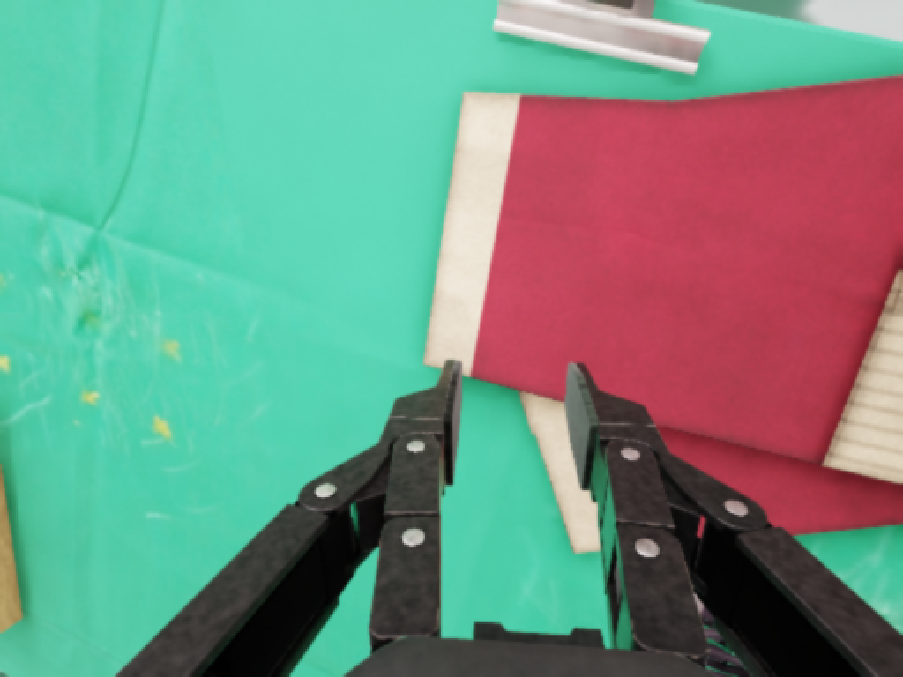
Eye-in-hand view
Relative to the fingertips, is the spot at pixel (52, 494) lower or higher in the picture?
lower

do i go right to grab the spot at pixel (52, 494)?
no

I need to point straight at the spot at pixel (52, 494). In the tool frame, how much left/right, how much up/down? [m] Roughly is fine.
left 0.31 metres, then down 0.17 metres

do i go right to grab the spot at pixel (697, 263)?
yes

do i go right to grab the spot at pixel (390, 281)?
no

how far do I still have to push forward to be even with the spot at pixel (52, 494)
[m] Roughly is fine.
0.13 metres

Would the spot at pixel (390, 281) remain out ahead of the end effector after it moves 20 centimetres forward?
no

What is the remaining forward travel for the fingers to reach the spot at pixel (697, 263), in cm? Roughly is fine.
5 centimetres

